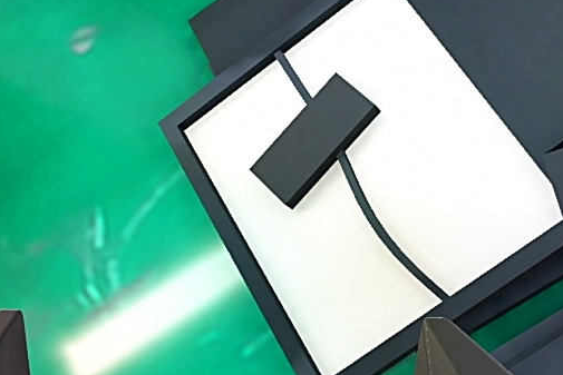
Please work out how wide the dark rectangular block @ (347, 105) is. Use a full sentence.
Edge to edge, the dark rectangular block @ (347, 105) spans 0.6 in.

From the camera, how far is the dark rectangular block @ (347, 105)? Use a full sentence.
The distance between the lens and the dark rectangular block @ (347, 105) is 9.7 in.

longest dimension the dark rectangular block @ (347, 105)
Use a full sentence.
Measured along its longest side, the dark rectangular block @ (347, 105) is about 1.4 in.

